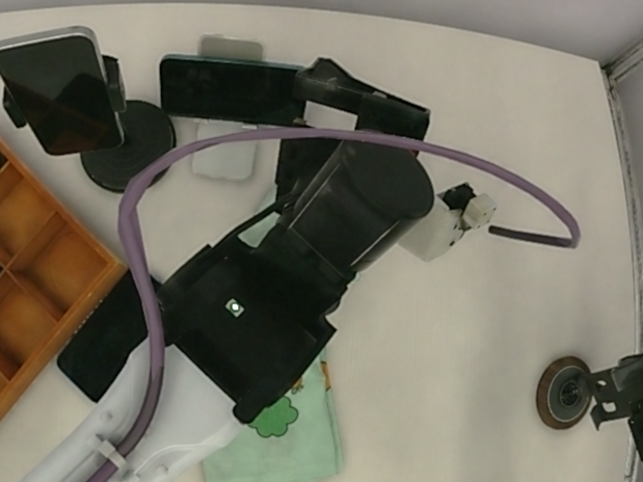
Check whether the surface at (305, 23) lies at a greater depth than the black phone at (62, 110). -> Yep
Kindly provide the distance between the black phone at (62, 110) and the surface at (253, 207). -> 243 millimeters
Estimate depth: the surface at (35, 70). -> 252 millimeters
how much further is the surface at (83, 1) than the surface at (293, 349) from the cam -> 323 millimeters
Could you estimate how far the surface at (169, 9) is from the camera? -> 535 millimeters
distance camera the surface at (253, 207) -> 507 millimeters
